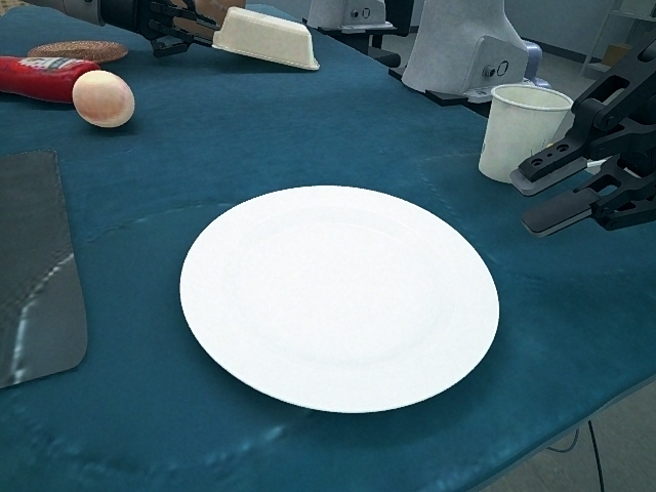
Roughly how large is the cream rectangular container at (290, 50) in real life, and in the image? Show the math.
True size ≈ 15.2 cm
Edge pixels: (222, 26), (312, 49)
Size in the image = √((312 - 222)² + (49 - 26)²) = 93 px
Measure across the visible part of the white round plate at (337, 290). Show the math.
True size ≈ 19.4 cm
Edge pixels: (181, 299), (497, 299)
Size in the image = 497 - 181 = 316 px
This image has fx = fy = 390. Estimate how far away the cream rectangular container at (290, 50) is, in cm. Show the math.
Depth = focal length · true size / size in the image = 390 · 15.2 / 93 = 63.7 cm
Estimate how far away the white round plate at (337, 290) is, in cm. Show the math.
Depth = focal length · true size / size in the image = 390 · 19.4 / 316 = 23.9 cm
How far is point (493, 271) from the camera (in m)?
0.297
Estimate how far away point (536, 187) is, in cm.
23.4
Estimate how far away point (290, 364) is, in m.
0.205
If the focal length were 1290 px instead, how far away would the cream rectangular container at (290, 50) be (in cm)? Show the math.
Depth = focal length · true size / size in the image = 1290 · 15.2 / 93 = 210.8 cm
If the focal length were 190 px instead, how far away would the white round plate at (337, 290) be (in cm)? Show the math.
Depth = focal length · true size / size in the image = 190 · 19.4 / 316 = 11.7 cm
